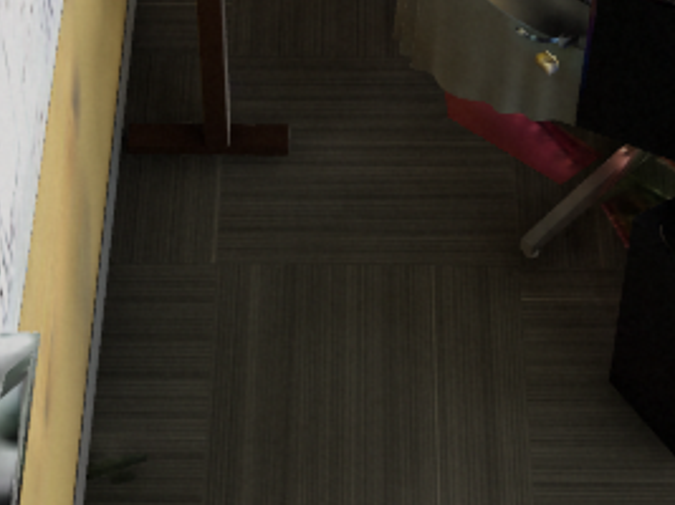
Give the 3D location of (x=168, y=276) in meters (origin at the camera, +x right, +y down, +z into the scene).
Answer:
(-0.339, 0.048, 4.120)

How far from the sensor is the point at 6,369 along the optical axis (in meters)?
2.644

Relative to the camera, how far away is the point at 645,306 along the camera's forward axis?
3686 millimetres

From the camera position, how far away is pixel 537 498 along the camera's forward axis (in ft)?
12.357

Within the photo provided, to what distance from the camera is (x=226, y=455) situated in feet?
12.554

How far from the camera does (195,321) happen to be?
13.260ft

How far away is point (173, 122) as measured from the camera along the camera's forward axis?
440.9 centimetres

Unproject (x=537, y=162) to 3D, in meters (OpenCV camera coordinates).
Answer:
(0.420, -0.189, 4.336)

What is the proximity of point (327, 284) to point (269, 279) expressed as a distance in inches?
4.61

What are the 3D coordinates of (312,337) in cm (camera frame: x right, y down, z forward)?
(-5.0, 16.6, 401.8)

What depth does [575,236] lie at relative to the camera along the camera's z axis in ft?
13.778

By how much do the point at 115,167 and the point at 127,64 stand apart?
0.336m

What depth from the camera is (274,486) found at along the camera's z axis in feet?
12.406

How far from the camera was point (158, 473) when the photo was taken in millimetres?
3799

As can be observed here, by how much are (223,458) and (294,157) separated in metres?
0.791
